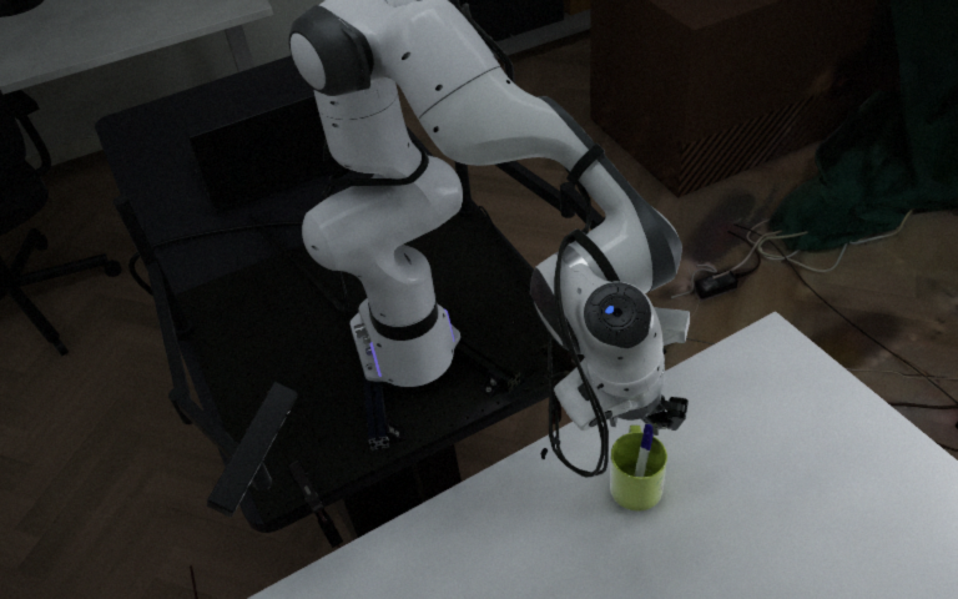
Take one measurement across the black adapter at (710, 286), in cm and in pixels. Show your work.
Physical size ≈ 13.6 cm
Endpoints: (694, 292), (736, 278)
Size in the image = √((736 − 694)² + (292 − 278)²) = 44 px
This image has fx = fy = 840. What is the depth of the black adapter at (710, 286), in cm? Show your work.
Depth = focal length × physical size / size in the image = 840 × 13.6 / 44 = 259.6 cm
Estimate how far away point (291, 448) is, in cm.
143.3
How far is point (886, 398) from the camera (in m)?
2.302
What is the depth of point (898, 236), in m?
2.737
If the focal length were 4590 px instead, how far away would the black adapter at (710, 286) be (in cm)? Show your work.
Depth = focal length × physical size / size in the image = 4590 × 13.6 / 44 = 1418.7 cm
